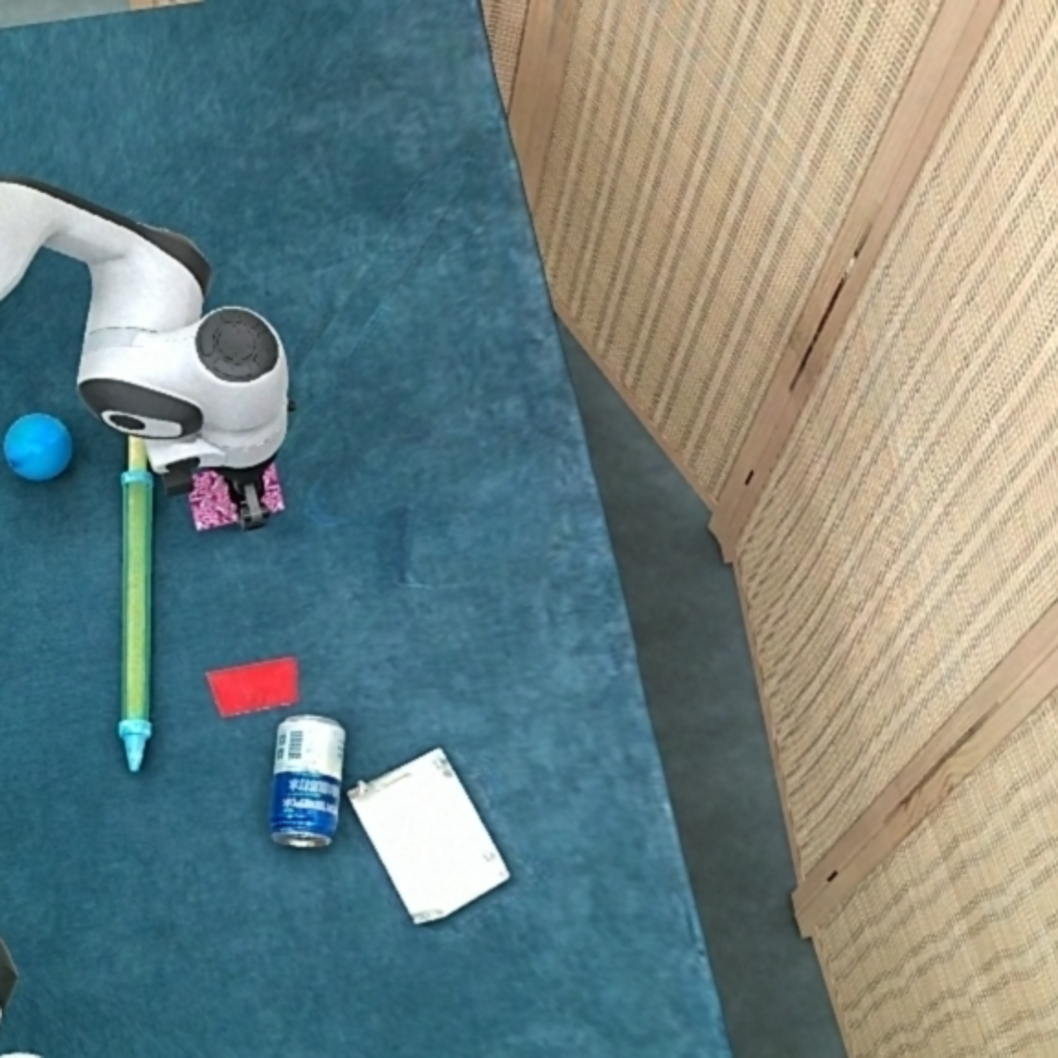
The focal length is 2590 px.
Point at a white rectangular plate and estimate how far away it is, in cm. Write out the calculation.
Pixel: (414, 814)
Edge pixels: (394, 769), (464, 903)
Size in the image = sqrt((464 - 394)**2 + (903 - 769)**2) = 151 px
Actual size ~ 14.8 cm
Depth = focal length * actual size / size in the image = 2590 * 14.8 / 151 = 253.9 cm
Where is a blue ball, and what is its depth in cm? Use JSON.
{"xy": [41, 439], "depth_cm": 254.0}
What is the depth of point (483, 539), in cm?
263.1
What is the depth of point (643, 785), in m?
2.569
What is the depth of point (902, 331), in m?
2.495
